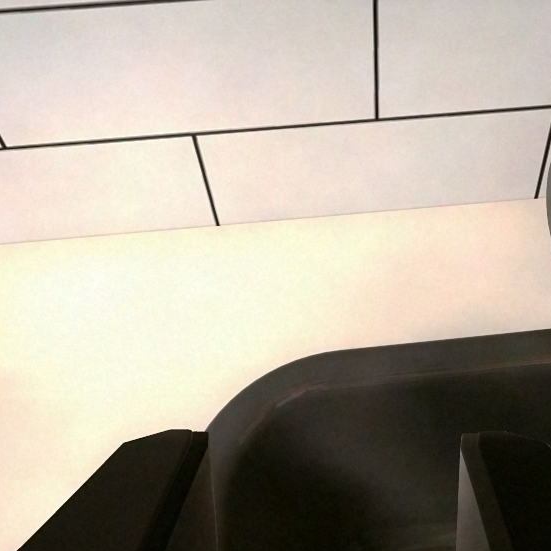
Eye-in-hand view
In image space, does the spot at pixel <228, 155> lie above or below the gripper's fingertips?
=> Above
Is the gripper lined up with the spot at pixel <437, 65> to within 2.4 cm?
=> No
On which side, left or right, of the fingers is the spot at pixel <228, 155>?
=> left
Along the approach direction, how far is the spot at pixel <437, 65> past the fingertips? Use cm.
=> 9.7
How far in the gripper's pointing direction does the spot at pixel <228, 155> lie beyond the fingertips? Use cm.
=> 10.4
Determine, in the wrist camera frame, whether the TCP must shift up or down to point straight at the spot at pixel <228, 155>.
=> up
